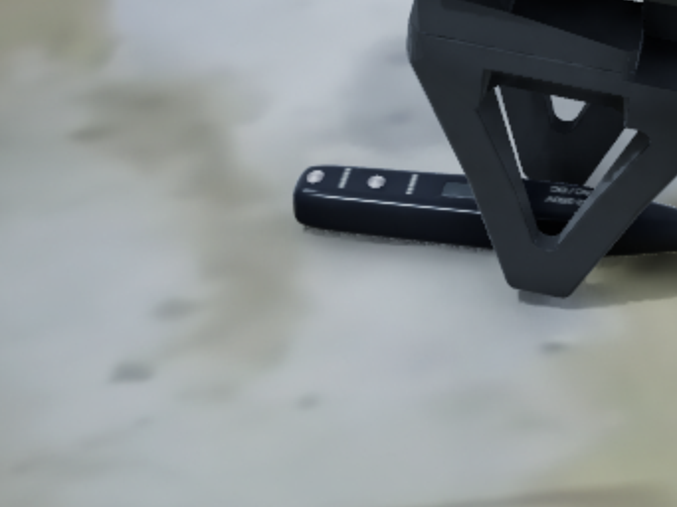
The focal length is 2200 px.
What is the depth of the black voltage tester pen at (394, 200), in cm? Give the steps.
True size ≈ 1.7 cm
Endpoints: (390, 239), (398, 170)
Size in the image = sqrt((398 - 390)^2 + (239 - 170)^2) = 69 px
Distance from the camera = focal length * true size / size in the image = 2200 * 1.7 / 69 = 54.2 cm
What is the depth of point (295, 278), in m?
0.51
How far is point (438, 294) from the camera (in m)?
0.50
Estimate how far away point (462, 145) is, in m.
0.46
